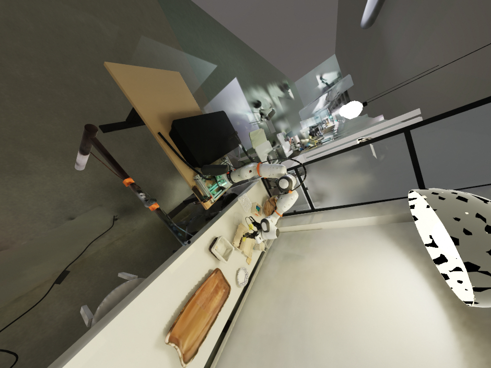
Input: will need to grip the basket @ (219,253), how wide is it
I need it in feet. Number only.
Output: 0.6
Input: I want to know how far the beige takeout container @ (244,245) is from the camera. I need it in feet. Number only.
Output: 4.7
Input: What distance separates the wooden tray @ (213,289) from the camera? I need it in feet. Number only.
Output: 3.6
